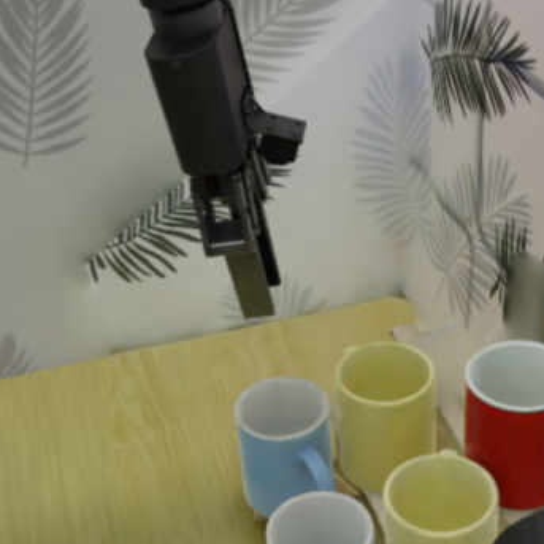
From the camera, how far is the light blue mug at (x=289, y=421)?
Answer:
Around 41.2 inches.
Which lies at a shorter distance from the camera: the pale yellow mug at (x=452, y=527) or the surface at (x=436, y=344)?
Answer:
The pale yellow mug at (x=452, y=527).
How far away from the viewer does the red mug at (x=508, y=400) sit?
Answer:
Around 34.7 inches.
